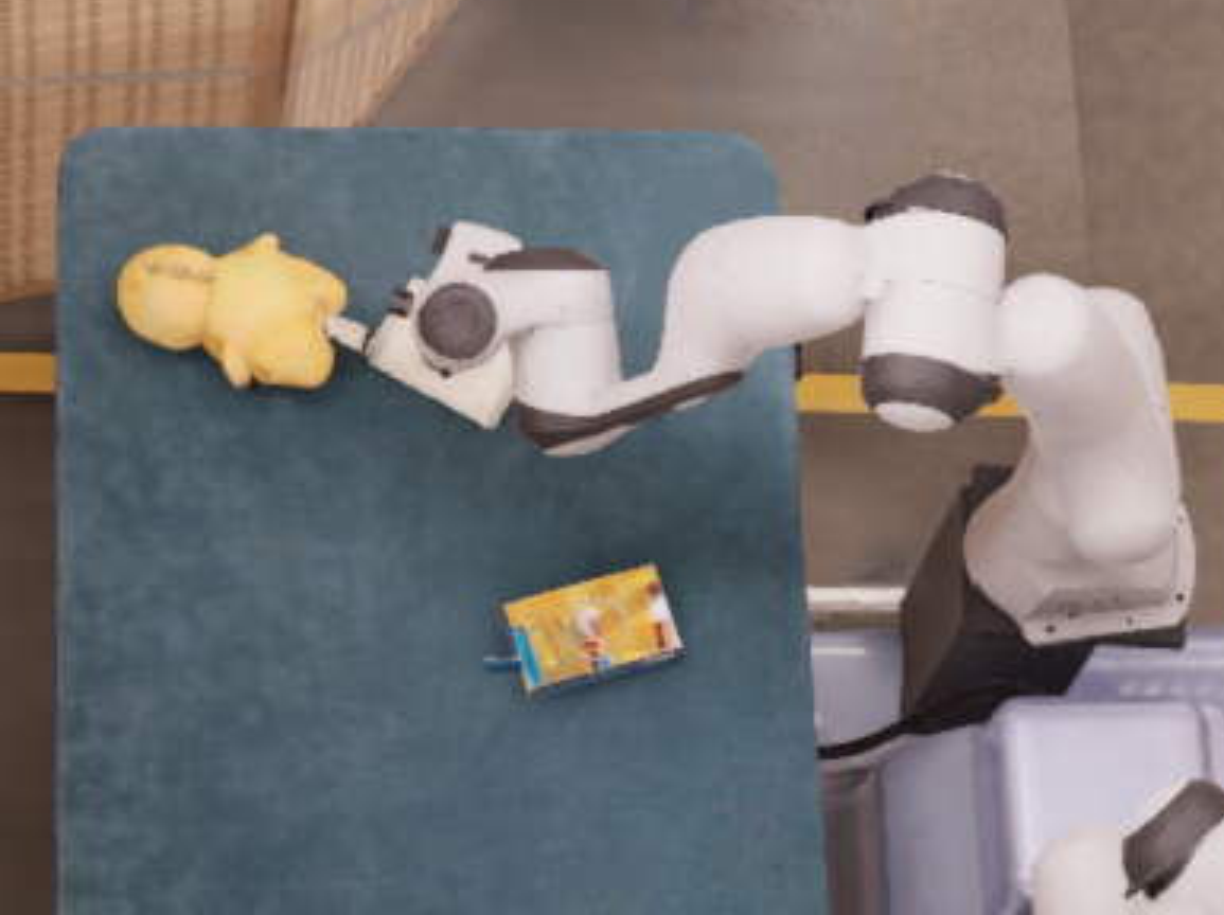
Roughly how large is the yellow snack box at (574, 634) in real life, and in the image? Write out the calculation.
True size ≈ 15.3 cm
Opposite edges: (512, 652), (667, 608)
Apparent size = √((667 - 512)² + (652 - 608)²) = 161 px
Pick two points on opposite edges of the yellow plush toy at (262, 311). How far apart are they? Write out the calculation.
True size ≈ 20.6 cm
Opposite edges: (120, 311), (340, 311)
Apparent size = 340 - 120 = 220 px
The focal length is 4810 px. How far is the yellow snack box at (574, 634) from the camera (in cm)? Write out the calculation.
Depth = focal length · true size / apparent size = 4810 · 15.3 / 161 = 457.1 cm
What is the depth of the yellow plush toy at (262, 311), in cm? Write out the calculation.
Depth = focal length · true size / apparent size = 4810 · 20.6 / 220 = 450.4 cm
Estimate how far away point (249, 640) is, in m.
4.460
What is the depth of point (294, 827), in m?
4.398
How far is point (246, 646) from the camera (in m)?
4.458
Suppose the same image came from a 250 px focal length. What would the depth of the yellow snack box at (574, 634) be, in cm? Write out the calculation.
Depth = focal length · true size / apparent size = 250 · 15.3 / 161 = 23.8 cm
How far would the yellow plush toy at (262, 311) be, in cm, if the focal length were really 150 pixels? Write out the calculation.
Depth = focal length · true size / apparent size = 150 · 20.6 / 220 = 14.0 cm
